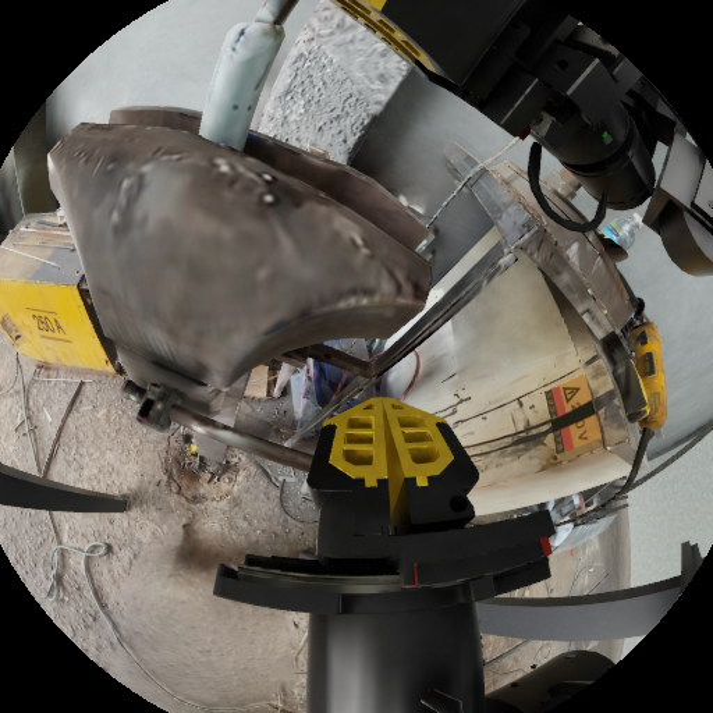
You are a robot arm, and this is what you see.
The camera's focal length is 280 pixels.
Would you say the grey hammer at column 233, row 77 or the black grinder cord at column 639, row 453 is farther from the camera? The black grinder cord.
The surface at column 393, row 301 or the surface at column 575, row 325: which one is farther away from the camera? The surface at column 575, row 325.
What's nearer the camera in this picture, the surface at column 163, row 422 or the surface at column 411, row 495? The surface at column 411, row 495.
Work out how far the surface at column 163, row 422 is from the grey hammer at column 233, row 77. Use cm. 15.3 cm.
Is the surface at column 261, row 185 out past 4 cm from the camera? Yes.
